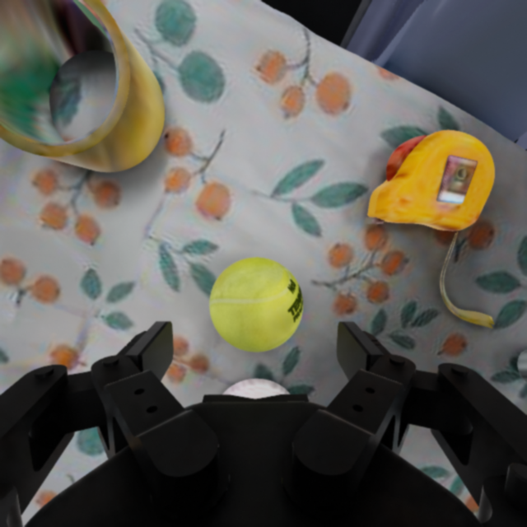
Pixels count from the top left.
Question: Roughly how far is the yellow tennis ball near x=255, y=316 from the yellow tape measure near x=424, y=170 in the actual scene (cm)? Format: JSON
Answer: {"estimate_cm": 15.0}

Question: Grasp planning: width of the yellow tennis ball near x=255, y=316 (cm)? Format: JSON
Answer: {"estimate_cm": 6.2}

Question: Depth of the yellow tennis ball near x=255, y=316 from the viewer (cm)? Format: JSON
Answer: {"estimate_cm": 16.7}

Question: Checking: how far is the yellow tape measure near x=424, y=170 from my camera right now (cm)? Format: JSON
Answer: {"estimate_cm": 18.7}

